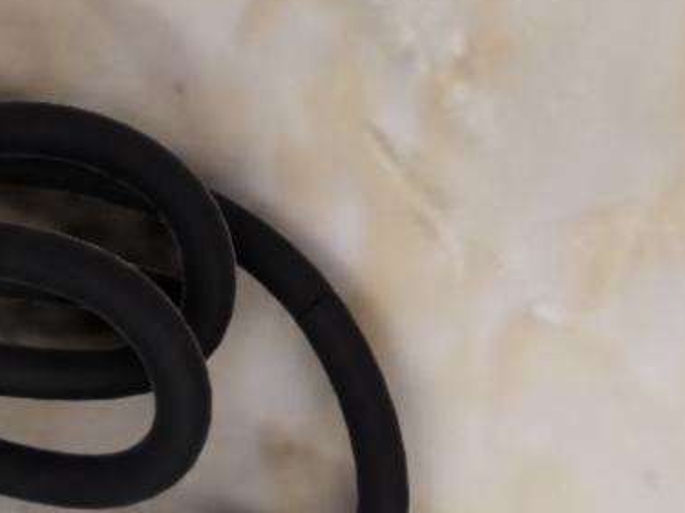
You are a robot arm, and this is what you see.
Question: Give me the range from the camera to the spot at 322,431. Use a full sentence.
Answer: The distance between the lens and the spot at 322,431 is 0.245 meters.

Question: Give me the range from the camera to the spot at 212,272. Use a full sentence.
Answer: The distance between the lens and the spot at 212,272 is 0.227 meters.

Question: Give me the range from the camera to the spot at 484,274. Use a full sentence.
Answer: The distance between the lens and the spot at 484,274 is 0.239 meters.

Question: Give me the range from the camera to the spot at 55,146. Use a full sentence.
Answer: The distance between the lens and the spot at 55,146 is 0.217 meters.

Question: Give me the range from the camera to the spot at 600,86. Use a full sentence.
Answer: The distance between the lens and the spot at 600,86 is 0.234 meters.

